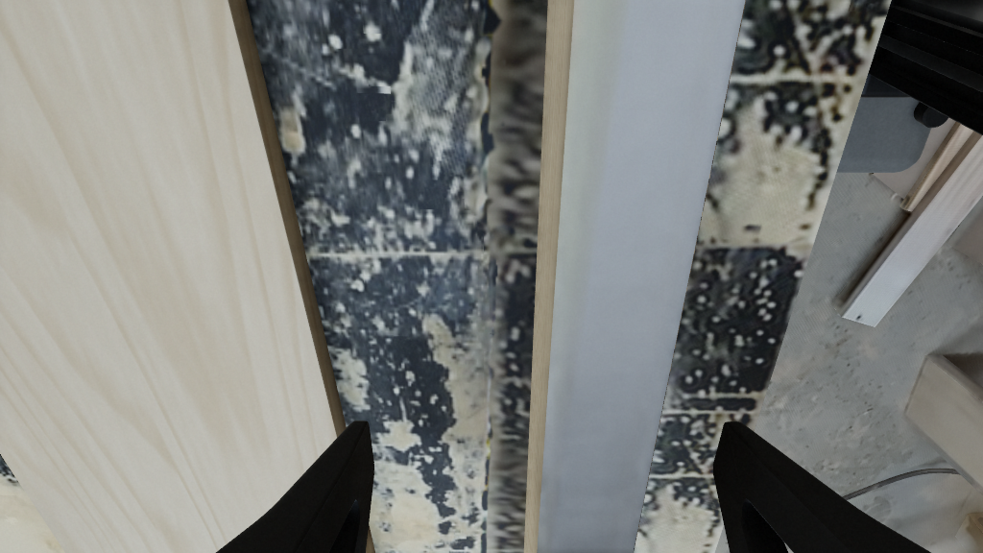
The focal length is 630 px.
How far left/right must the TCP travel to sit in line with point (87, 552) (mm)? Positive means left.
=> 259
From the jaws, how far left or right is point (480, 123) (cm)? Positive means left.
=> 1.5
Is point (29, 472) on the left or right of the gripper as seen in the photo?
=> left
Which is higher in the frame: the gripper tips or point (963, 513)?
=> The gripper tips.
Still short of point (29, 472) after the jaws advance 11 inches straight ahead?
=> No.
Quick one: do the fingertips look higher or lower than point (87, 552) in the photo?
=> Higher.
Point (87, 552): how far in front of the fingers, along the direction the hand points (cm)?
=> 15.2
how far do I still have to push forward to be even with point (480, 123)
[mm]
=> 165
